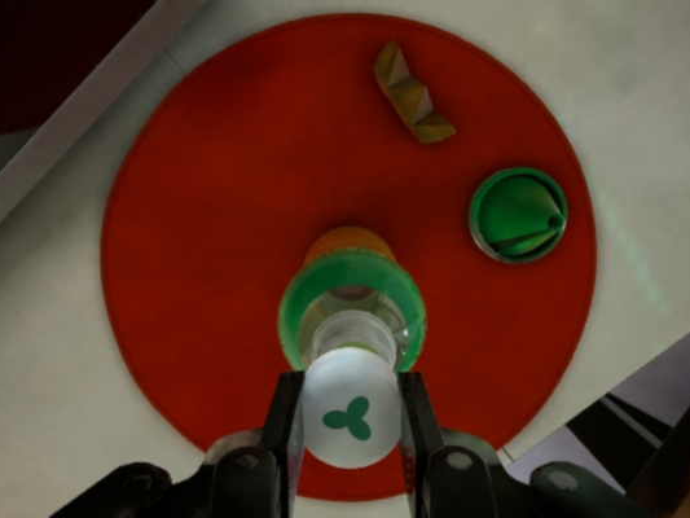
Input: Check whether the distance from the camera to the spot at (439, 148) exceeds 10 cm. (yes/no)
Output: Yes
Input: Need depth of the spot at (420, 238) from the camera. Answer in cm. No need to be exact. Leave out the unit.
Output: 36
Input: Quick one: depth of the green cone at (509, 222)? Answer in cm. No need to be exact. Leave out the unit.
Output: 32
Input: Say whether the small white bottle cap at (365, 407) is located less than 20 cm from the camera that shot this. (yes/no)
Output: Yes
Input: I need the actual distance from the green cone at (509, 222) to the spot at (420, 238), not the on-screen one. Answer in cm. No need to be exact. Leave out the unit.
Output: 7
